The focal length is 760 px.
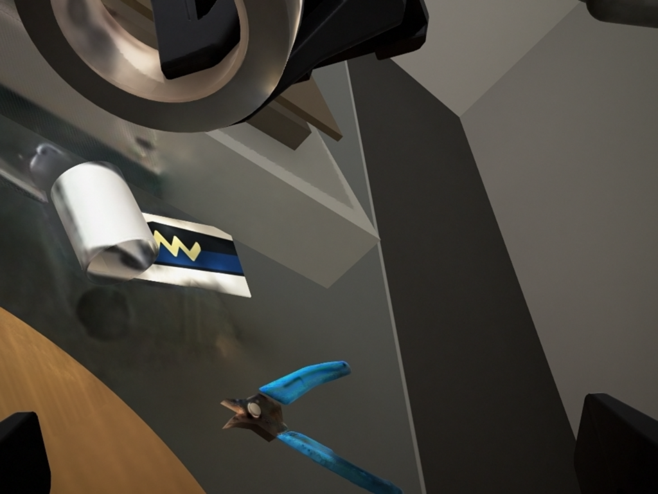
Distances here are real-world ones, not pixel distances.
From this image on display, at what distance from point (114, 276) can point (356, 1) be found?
0.227 metres

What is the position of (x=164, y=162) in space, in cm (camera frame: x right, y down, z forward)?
(-9.7, -5.0, 44.6)

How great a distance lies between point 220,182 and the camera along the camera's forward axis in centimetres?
46.1

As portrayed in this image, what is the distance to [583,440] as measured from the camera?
114 mm

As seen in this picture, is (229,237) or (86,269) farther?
(229,237)

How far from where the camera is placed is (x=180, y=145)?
44.0 centimetres

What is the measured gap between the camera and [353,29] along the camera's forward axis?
210mm

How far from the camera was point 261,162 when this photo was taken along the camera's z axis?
463mm

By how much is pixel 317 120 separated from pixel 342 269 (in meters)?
0.110

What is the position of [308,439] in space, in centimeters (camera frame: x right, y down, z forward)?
(-1.1, 10.1, 39.6)

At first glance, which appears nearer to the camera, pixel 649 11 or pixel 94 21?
pixel 94 21

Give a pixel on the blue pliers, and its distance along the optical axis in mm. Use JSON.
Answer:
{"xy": [254, 406], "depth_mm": 385}

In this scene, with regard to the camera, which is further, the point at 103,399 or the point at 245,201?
the point at 245,201

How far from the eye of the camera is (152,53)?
0.608ft

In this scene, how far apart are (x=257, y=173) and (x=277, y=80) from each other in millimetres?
296

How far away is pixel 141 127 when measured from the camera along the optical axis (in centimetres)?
42.9

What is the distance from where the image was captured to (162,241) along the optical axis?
1.425 ft

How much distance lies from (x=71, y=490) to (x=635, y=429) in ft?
0.755

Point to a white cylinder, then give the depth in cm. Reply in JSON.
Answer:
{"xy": [114, 243], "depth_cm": 35.5}
